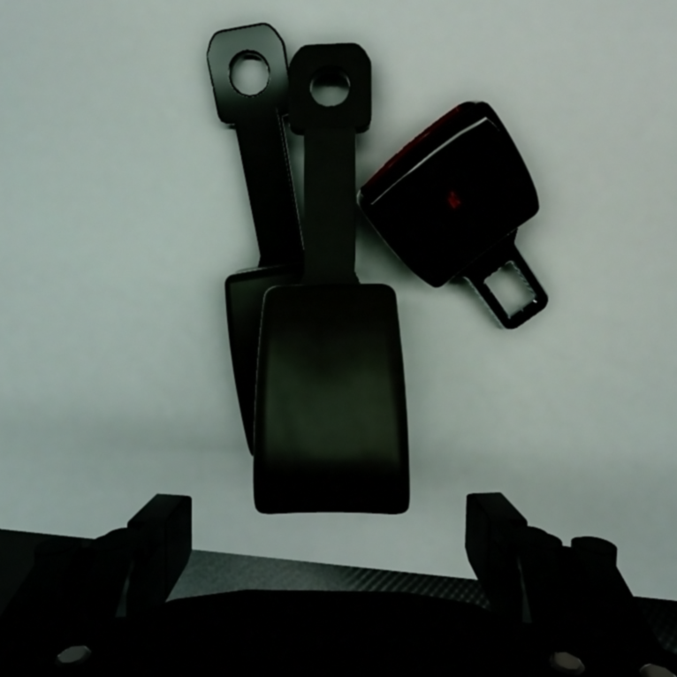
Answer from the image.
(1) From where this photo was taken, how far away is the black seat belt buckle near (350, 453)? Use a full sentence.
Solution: The estimated depth of the black seat belt buckle near (350, 453) from the camera is 15.7 cm.
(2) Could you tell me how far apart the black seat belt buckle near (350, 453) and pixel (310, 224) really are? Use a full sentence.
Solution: Taking depth into account, the black seat belt buckle near (350, 453) and pixel (310, 224) are 7.7 cm apart.
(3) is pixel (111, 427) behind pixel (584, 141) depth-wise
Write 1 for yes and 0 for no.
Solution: 1
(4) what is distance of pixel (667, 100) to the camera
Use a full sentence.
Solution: The camera sees pixel (667, 100) at a depth of 18.6 cm.
